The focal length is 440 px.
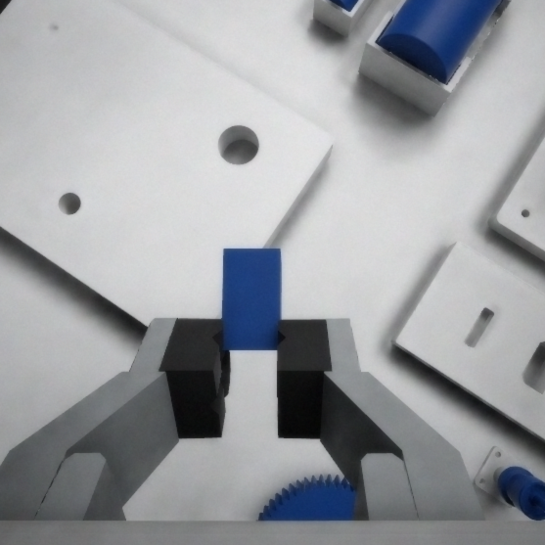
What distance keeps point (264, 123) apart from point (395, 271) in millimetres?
83

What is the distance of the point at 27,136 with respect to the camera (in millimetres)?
186

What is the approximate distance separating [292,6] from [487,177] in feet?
0.389

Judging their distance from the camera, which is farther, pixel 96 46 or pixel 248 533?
pixel 96 46

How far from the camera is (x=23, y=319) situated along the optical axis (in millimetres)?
190

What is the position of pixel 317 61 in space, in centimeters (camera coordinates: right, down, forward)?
(2.1, -9.6, 20.1)

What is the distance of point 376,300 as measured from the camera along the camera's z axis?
0.186 m

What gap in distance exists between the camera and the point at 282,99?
0.199 meters

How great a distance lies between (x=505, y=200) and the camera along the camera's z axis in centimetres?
18.2

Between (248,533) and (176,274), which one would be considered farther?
(176,274)

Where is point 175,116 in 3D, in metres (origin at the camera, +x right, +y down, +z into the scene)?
(-0.040, -0.065, 0.185)

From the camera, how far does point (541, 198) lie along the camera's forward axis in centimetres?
18.0

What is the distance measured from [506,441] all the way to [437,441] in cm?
14.3

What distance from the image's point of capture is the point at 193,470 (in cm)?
18.0

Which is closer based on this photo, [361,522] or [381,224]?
[361,522]

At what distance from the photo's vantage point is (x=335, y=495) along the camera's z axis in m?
0.166

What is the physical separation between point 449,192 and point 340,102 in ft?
0.207
